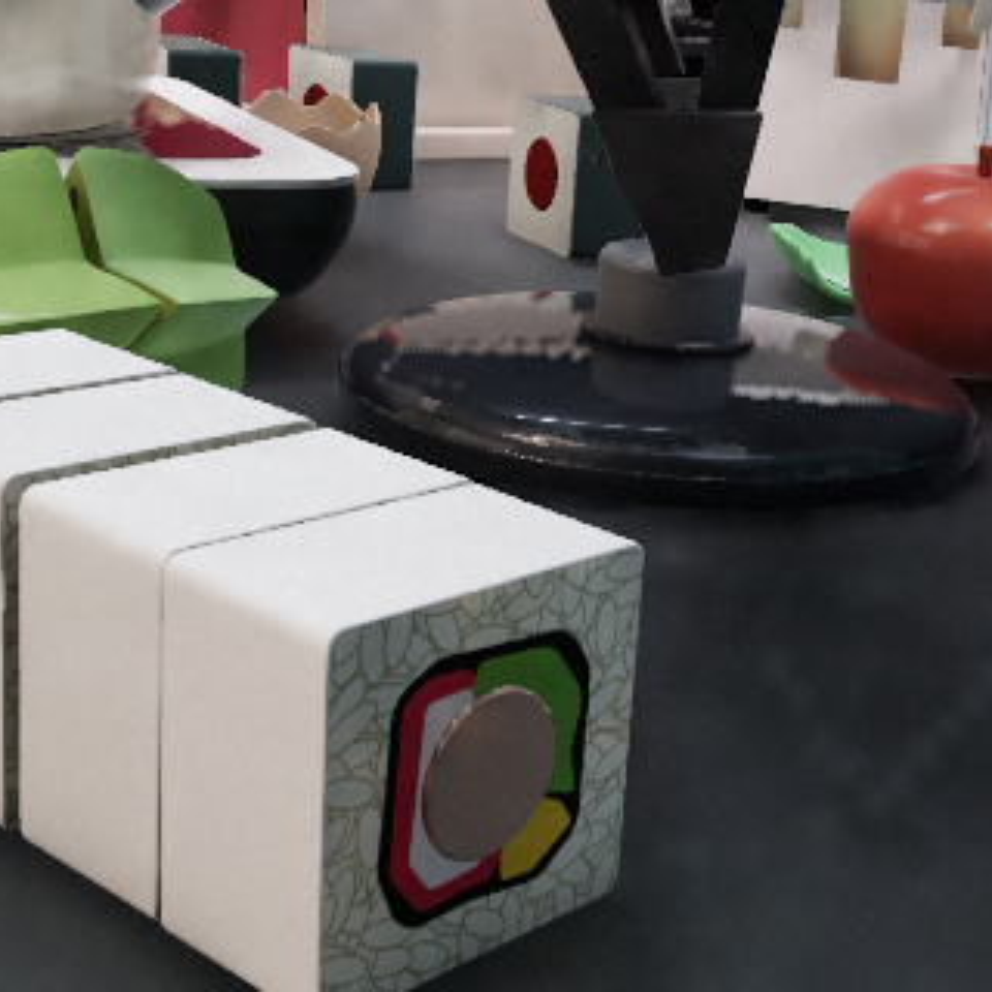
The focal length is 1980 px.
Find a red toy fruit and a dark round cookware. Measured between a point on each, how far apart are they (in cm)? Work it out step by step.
Red toy fruit: pixel (937, 258), depth ≈ 38.4 cm
Dark round cookware: pixel (829, 429), depth ≈ 31.6 cm
Offset in the image plane ≈ 4.3 cm
Depth offset = 38.4 − 31.6 = 6.8 cm
Straight-line distance = √(offset in the image plane² + depth offset²) = √(4.3² + 6.8²) = 8.0 cm
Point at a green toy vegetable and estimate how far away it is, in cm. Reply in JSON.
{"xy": [826, 255], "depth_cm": 49.7}
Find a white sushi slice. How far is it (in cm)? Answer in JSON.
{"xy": [113, 801], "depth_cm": 17.6}
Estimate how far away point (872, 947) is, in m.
0.185
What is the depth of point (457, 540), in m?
0.174
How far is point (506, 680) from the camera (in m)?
0.169
